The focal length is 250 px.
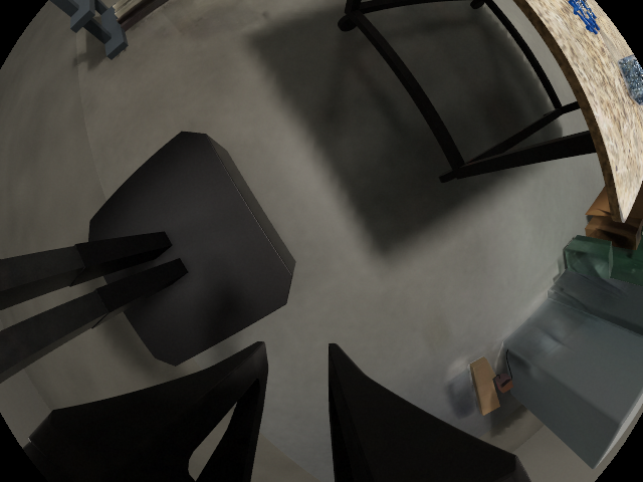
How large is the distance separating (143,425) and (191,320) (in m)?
0.787

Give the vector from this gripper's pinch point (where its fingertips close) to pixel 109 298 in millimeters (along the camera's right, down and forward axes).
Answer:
(-376, 61, 245)

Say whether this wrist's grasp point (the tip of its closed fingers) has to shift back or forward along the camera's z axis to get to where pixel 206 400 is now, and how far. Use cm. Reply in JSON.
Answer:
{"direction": "back", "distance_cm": 4.9}

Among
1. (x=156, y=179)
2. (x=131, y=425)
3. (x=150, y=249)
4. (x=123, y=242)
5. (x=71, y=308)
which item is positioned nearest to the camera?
(x=131, y=425)

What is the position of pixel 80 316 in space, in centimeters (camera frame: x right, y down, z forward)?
(-38.0, 12.0, 25.3)

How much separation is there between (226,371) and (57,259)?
1.497 feet

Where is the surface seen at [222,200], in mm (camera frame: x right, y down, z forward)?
(-273, -112, 651)

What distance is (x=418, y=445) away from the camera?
2.4 centimetres

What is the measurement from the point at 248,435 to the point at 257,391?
0.64 inches

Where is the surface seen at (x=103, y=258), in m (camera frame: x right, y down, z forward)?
(-0.429, 0.035, 0.364)

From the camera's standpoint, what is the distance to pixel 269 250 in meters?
0.672

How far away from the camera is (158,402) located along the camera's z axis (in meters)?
0.032

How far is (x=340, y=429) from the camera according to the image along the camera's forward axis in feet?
0.202

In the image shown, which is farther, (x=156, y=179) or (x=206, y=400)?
(x=156, y=179)

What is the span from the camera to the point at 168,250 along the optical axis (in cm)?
65.4

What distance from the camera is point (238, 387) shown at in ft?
0.182

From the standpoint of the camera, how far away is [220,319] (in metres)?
0.684

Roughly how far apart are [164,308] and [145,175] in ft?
1.392

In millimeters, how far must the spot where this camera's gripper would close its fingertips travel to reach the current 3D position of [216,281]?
657

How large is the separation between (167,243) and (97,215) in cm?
34.6

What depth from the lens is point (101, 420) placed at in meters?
0.020

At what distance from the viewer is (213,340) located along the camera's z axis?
68.9 cm

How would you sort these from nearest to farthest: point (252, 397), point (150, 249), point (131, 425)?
point (131, 425), point (252, 397), point (150, 249)

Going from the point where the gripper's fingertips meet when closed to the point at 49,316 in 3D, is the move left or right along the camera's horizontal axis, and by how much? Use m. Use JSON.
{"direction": "left", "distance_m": 0.378}

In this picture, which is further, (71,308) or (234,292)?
(234,292)

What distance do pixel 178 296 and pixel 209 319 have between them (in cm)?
12.1

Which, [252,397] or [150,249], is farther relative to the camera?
[150,249]
